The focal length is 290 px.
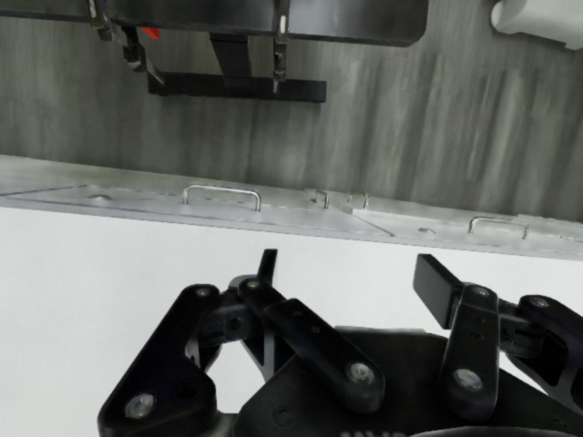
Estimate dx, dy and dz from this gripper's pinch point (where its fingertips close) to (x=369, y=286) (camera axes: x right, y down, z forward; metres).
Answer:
(0.056, 0.051, 0.153)

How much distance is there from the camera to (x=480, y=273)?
33.8 cm

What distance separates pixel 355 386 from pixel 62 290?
12.75 inches

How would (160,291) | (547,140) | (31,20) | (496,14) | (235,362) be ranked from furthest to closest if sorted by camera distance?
1. (547,140)
2. (496,14)
3. (31,20)
4. (235,362)
5. (160,291)

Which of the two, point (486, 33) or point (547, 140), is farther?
point (547, 140)

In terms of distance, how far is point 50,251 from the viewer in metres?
0.28

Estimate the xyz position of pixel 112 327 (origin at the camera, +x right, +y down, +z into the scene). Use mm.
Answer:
(-182, 111, 295)

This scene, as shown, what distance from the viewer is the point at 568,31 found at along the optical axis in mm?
1055

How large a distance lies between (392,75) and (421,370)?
1261mm

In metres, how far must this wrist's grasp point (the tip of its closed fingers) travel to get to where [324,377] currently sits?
0.10

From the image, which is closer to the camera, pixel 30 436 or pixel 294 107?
pixel 30 436

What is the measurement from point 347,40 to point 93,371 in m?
0.50

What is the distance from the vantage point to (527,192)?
1.29m

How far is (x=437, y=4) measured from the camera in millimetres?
1105

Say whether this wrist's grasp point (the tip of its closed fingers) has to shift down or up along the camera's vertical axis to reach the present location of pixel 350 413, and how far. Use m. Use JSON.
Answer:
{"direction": "down", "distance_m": 0.020}

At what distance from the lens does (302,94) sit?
1.01 m

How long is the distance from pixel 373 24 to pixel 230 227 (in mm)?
329

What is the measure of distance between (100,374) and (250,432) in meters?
0.33

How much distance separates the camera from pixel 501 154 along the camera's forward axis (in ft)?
4.08

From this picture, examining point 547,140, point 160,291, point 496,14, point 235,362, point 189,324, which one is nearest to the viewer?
point 189,324

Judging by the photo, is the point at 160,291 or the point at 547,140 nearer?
the point at 160,291

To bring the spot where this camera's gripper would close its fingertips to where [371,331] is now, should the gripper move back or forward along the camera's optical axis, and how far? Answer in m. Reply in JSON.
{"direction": "back", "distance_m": 0.077}

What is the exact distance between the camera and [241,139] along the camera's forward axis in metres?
1.10

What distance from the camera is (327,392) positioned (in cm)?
7.1

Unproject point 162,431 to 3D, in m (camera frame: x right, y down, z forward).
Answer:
(-0.027, 0.045, 0.062)

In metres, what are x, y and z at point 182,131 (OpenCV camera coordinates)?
(-0.402, -0.321, 1.070)

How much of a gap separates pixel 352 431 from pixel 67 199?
0.39m
